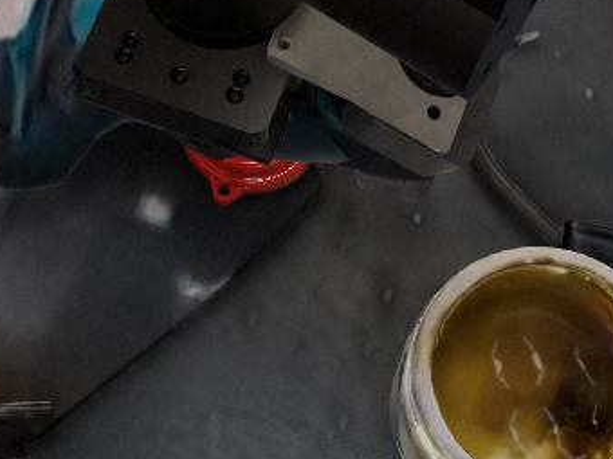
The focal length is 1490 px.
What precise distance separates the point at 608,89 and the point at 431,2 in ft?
1.062

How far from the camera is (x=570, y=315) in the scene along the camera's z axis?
1.996 ft

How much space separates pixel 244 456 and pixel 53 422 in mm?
80

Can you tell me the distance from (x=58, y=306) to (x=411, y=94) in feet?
0.699

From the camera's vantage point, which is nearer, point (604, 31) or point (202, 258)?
point (202, 258)

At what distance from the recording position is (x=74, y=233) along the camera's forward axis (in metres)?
0.641

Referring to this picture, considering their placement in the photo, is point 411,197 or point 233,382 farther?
point 233,382

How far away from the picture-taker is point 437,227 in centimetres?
66.0

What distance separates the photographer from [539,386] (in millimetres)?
600

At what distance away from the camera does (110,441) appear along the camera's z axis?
0.623m

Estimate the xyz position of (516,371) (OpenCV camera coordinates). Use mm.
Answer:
(86, 58, 604)

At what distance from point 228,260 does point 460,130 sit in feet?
0.564

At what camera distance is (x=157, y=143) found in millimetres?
657

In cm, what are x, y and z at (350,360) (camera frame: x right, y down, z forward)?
(1.9, 5.7, 63.8)

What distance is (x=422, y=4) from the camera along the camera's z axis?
38.2 cm

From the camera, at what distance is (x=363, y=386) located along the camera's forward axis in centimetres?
63.5

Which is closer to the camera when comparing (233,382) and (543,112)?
(233,382)
